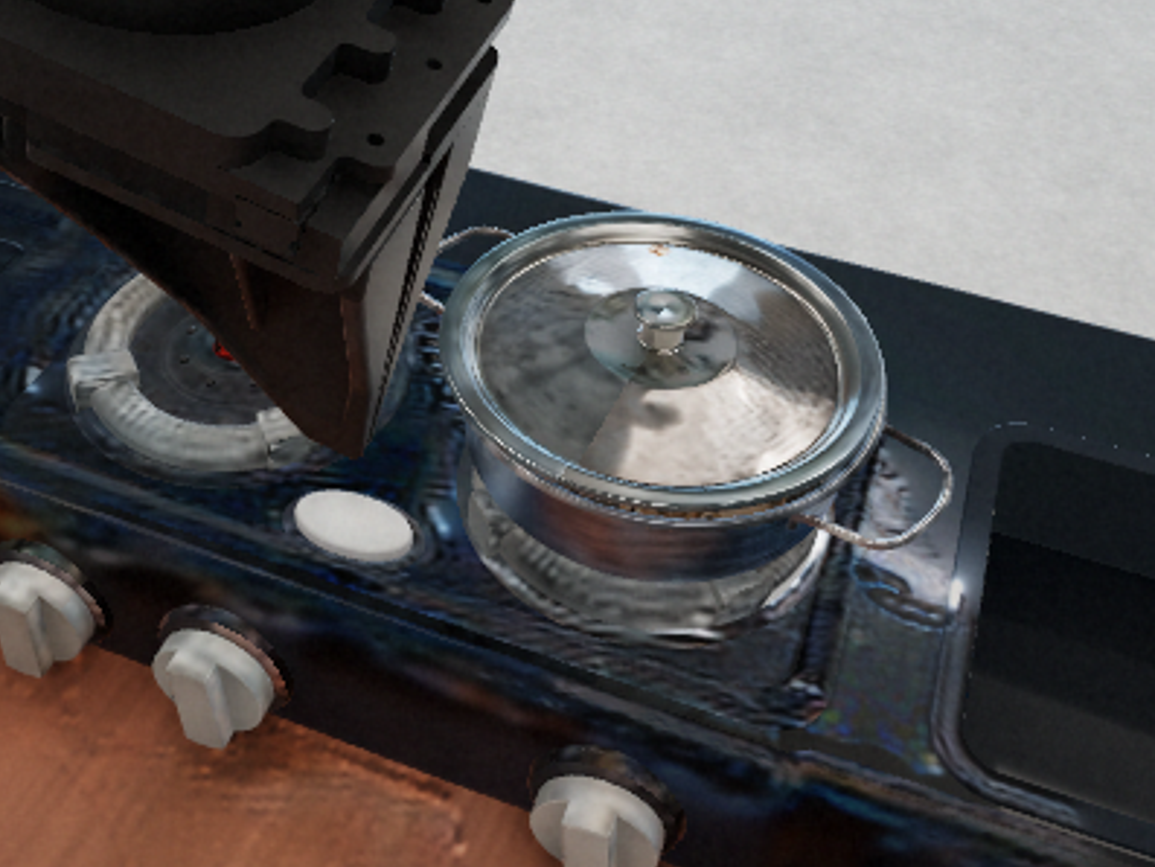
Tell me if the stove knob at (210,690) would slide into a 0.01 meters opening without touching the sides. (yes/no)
no

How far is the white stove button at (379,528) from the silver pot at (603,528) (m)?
0.059

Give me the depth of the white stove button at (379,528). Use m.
0.313

